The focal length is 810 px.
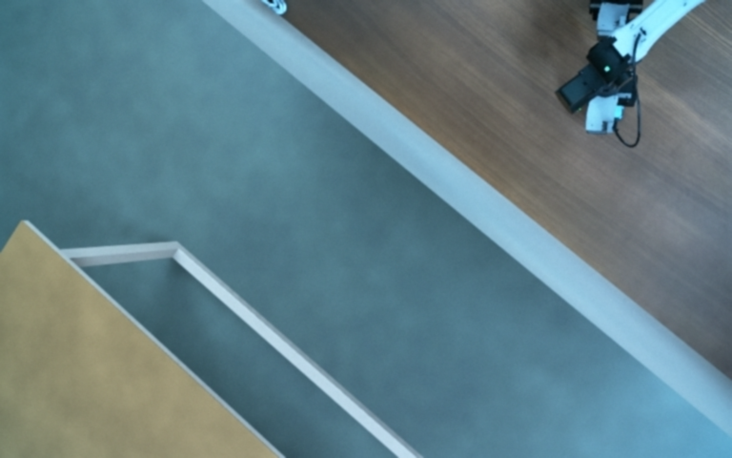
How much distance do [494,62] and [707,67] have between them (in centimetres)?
43.7

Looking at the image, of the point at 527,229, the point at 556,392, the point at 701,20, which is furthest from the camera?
the point at 556,392

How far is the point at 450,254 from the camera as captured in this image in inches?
101.08

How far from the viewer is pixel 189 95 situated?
282.0 centimetres

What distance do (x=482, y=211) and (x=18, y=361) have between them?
59.05 inches

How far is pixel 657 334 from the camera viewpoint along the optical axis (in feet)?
4.634

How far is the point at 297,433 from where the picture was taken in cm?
273.0

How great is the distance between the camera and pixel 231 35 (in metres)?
2.770

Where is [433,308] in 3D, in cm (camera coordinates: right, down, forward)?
(21.5, 25.4, 258.7)

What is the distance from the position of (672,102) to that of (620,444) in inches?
46.71

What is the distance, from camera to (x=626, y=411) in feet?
7.952

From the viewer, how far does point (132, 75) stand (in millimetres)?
2884

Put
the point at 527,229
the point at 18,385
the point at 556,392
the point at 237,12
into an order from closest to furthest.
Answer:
the point at 237,12, the point at 527,229, the point at 18,385, the point at 556,392

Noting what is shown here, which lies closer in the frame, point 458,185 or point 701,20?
point 458,185

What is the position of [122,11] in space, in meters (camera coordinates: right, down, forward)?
(-0.869, -0.774, 2.890)

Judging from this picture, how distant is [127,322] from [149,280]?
839 millimetres

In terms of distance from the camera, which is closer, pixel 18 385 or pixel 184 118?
pixel 18 385

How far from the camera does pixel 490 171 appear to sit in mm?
1788

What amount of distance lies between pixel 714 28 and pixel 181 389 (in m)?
1.471

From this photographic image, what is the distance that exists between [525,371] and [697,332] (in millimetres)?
886

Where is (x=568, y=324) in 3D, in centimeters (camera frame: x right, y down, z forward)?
(61.7, 29.2, 246.7)

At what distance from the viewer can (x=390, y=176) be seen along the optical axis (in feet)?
8.591

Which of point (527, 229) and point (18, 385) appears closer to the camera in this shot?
point (527, 229)
